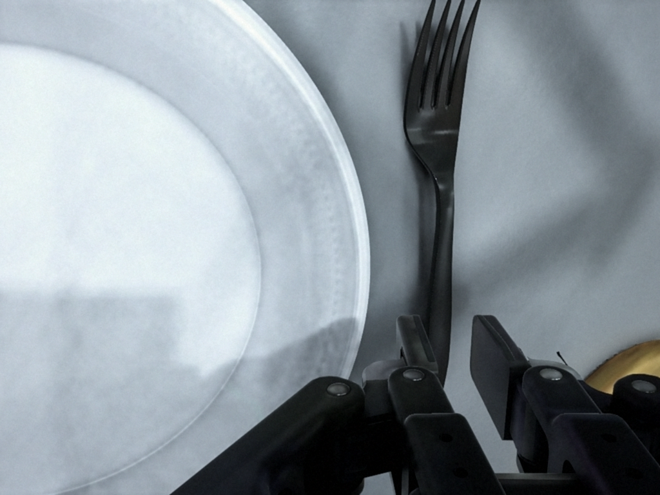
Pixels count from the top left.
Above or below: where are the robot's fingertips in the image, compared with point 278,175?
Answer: below
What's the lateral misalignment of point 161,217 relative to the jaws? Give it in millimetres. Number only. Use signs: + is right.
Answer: -96
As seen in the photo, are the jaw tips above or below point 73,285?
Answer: below
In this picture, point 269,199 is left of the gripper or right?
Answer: left
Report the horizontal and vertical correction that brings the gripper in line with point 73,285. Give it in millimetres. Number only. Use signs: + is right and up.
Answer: (-124, +16)
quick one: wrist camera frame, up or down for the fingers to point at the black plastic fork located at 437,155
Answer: up
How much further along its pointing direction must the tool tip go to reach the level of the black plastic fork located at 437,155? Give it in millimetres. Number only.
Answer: 64
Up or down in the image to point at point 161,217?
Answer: up
